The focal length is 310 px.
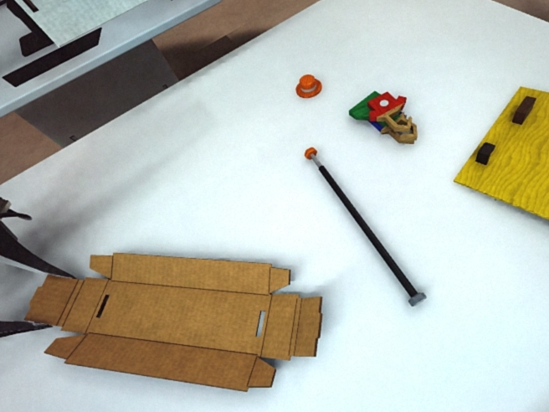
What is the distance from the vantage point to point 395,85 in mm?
377

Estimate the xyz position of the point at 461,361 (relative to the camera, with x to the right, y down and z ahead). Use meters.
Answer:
(0.146, 0.120, 0.216)

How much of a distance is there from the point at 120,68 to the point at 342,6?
56.5 centimetres

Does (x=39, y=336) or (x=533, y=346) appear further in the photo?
(x=39, y=336)

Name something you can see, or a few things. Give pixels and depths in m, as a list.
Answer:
- red toy [384, 111]: 0.333 m
- rail [418, 299]: 0.234 m
- cardboard box [160, 300]: 0.316 m

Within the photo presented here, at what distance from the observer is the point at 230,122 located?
42.6cm

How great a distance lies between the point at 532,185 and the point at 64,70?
73.7 cm

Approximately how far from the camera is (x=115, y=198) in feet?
1.355

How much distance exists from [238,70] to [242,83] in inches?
1.27

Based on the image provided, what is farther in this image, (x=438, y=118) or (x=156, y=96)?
(x=156, y=96)

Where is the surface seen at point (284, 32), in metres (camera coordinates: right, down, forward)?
(0.023, -0.280, 0.500)

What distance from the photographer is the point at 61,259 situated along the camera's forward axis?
38.7 cm

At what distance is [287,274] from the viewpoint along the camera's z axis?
10.84 inches

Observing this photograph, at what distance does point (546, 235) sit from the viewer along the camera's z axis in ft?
0.784

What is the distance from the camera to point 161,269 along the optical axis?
1.067 feet

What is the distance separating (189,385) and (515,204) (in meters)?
0.329

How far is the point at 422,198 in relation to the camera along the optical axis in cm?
29.1

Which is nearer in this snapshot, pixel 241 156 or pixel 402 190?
pixel 402 190
